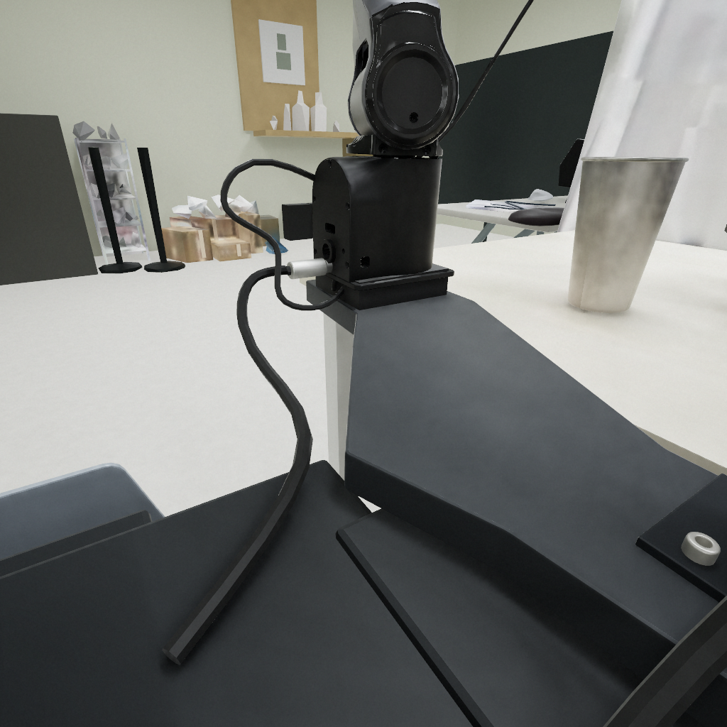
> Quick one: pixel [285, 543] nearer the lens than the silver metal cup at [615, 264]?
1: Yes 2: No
1
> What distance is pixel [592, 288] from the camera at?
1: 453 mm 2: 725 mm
1
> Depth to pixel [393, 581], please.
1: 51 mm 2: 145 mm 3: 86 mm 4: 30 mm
2
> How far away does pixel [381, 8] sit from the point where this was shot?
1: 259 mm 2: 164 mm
1
